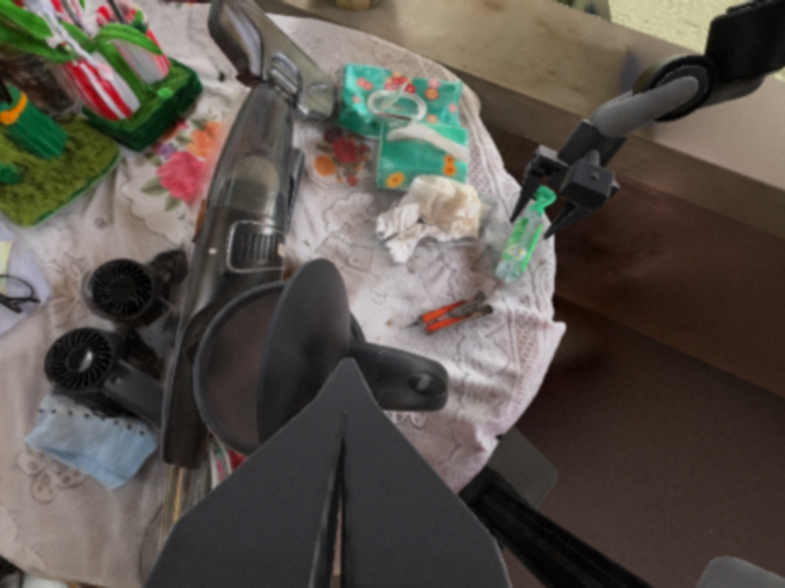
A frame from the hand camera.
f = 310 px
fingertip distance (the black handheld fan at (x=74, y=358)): 0.443 m.
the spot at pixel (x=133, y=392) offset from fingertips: Left: 0.279 m, down: 0.212 m, forward: 0.193 m.
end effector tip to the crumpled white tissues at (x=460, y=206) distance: 0.401 m.
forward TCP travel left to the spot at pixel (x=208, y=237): 0.265 m.
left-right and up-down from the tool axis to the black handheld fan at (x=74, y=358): Left: 0.351 m, down: 0.172 m.
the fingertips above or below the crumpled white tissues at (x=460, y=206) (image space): Below.
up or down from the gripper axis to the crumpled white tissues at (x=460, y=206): Down.
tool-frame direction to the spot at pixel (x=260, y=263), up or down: Down.
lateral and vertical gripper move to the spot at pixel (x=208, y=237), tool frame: Left: 0.177 m, down: 0.034 m.
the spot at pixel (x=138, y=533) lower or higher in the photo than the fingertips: Lower.
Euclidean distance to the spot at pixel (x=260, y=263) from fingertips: 0.291 m.
